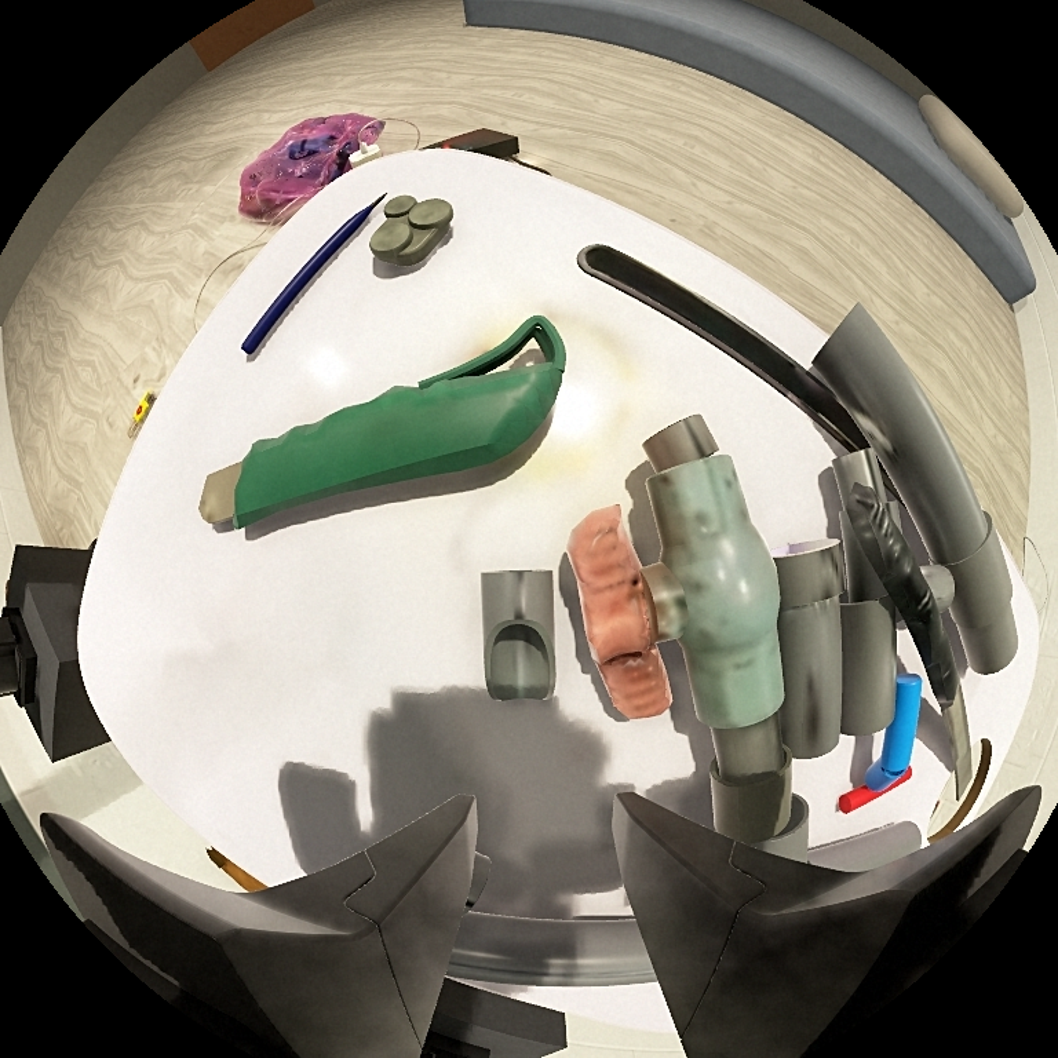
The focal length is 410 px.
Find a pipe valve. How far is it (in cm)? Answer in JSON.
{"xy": [704, 579], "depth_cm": 10.7}
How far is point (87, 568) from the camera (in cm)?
23.0
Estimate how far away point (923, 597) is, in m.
0.098
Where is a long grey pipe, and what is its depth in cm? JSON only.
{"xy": [960, 540], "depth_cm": 10.8}
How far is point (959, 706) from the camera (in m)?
0.111
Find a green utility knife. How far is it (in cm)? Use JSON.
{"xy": [471, 407], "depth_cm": 12.7}
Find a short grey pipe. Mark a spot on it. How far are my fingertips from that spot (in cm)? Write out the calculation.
Where the fingertips would meet: pixel (545, 816), depth ~ 7.6 cm
Short grey pipe: pixel (513, 628), depth ~ 13.9 cm
Ahead = object depth - fingertip depth = 13.9 - 7.6 = 6.3 cm
Right of the fingertips ~ -0.9 cm
Down from the fingertips ~ -2.9 cm
Straight-line distance = sqrt(ahead**2 + right**2 + down**2) = sqrt(6.3**2 + (-0.9)**2 + (-2.9)**2) = 7.0 cm
